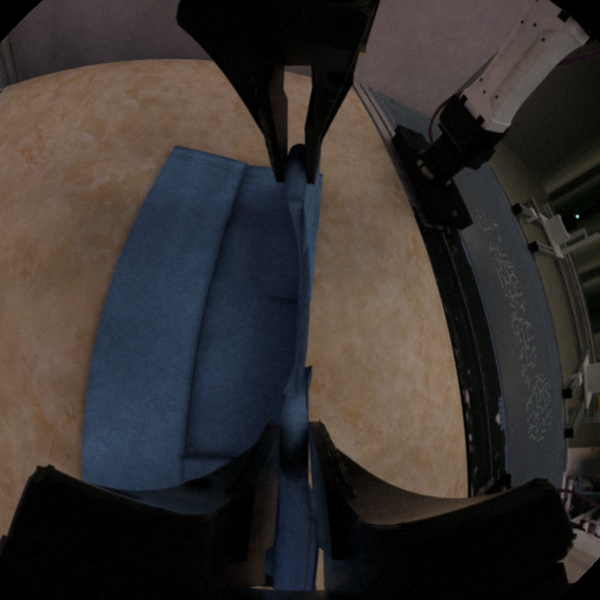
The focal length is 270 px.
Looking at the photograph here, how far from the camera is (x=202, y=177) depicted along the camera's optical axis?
9.65 inches

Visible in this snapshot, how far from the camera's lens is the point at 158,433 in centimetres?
17.1

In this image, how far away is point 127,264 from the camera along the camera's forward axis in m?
0.20

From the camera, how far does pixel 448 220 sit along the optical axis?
35.1cm

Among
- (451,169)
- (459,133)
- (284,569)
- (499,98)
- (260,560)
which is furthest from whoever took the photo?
(451,169)

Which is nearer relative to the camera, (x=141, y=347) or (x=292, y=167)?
(x=292, y=167)

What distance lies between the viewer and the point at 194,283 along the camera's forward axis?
0.21 metres

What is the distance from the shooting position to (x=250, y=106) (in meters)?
0.10

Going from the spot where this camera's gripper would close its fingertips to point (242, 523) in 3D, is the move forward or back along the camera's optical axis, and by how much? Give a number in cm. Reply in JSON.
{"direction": "back", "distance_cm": 7.6}

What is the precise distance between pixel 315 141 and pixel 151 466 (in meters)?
0.24

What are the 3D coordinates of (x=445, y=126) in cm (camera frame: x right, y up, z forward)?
(20.4, 24.3, 29.0)

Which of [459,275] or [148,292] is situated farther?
[459,275]

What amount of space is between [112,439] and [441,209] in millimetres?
467

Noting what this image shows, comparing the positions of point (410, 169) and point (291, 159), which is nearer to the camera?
point (291, 159)

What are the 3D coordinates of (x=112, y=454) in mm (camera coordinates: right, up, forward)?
(-144, -119, 150)

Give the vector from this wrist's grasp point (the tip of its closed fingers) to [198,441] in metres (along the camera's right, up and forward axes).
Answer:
(-0.077, -0.057, 0.064)

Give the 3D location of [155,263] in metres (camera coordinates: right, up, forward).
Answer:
(-0.122, 0.031, 0.206)

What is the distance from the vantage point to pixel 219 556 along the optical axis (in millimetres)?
29

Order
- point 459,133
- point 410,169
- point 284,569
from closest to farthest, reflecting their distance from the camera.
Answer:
point 284,569, point 459,133, point 410,169

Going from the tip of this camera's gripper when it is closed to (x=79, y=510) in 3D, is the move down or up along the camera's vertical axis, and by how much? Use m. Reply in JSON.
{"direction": "up", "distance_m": 0.033}

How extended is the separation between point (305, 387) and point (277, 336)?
0.09 metres

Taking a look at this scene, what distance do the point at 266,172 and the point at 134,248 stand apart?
15.8 centimetres

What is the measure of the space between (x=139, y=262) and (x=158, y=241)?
0.03 m

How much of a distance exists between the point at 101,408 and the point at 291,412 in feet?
0.52

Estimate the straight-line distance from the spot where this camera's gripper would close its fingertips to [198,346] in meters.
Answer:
0.12

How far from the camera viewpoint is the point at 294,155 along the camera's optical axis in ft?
0.47

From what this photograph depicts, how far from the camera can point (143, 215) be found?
212 mm
